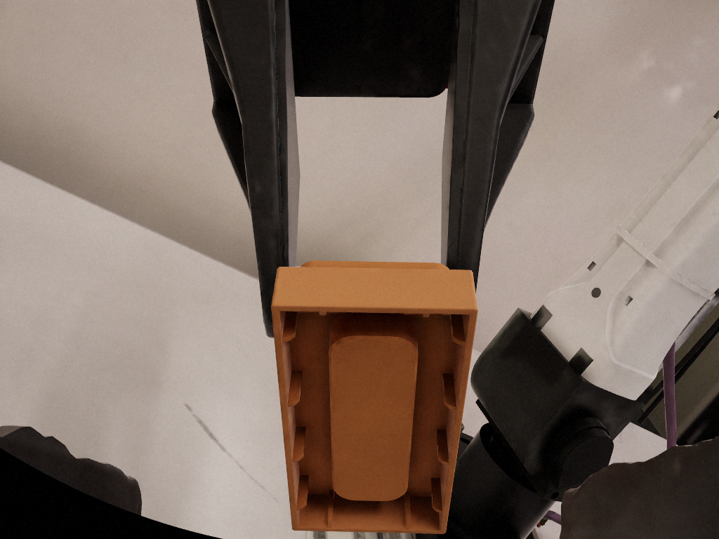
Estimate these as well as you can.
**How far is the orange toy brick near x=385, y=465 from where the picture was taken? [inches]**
5.8 in

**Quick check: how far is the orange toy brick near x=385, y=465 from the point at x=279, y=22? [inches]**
3.4 in

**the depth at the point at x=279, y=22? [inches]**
5.7 in

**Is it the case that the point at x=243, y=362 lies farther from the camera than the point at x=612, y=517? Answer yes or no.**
yes

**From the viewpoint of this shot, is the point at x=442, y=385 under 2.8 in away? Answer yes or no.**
no

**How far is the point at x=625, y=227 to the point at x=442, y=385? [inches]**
12.2 in

